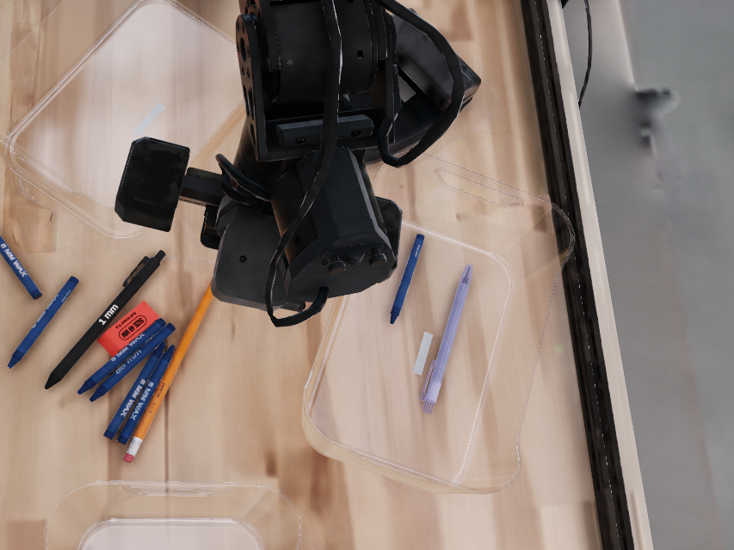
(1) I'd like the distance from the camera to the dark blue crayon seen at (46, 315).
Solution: ~77.9 cm
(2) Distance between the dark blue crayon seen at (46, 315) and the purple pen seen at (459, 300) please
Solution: ~34.5 cm
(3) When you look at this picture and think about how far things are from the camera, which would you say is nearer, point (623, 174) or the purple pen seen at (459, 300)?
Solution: the purple pen seen at (459, 300)
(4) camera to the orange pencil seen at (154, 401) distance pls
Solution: ~77.5 cm
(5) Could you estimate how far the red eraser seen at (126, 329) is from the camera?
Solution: ~79.0 cm
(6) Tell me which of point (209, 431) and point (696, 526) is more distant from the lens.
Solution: point (696, 526)
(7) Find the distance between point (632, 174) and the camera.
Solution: ~199.6 cm
